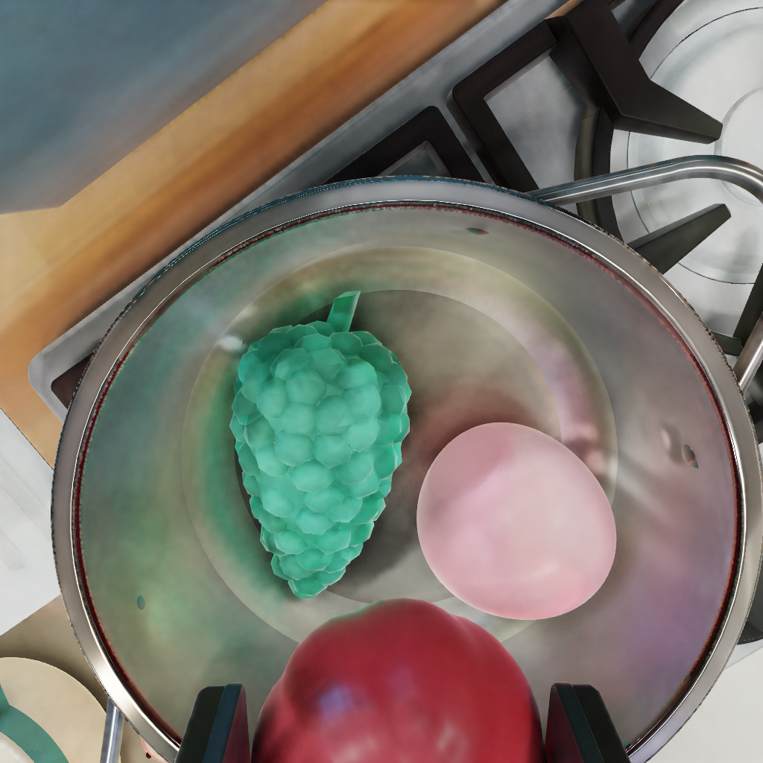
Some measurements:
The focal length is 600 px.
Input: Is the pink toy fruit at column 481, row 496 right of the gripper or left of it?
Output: Right
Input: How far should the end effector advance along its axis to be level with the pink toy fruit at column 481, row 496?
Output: Approx. 1.4 inches
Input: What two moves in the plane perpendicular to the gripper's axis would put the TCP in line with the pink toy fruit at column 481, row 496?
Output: 0.7 inches right, then 1.0 inches up
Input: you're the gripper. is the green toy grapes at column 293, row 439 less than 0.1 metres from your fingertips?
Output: Yes
